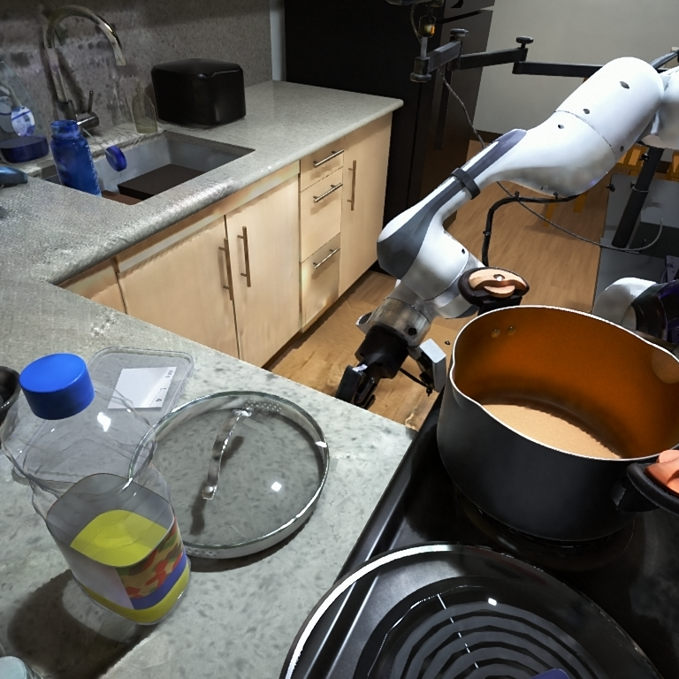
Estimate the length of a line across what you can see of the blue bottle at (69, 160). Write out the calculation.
Actual span: about 9.6 cm
Opposite edges: (54, 165), (91, 155)
Span in pixels = sqrt((91 - 54)^2 + (165 - 155)^2) = 38 px
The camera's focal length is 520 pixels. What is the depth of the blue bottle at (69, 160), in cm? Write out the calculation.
Distance = focal length * actual span / span in pixels = 520 * 9.6 / 38 = 131.4 cm
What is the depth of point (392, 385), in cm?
204.2
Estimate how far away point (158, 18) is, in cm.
175.2
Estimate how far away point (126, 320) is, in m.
0.855
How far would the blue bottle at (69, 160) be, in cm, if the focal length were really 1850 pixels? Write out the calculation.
Distance = focal length * actual span / span in pixels = 1850 * 9.6 / 38 = 467.4 cm
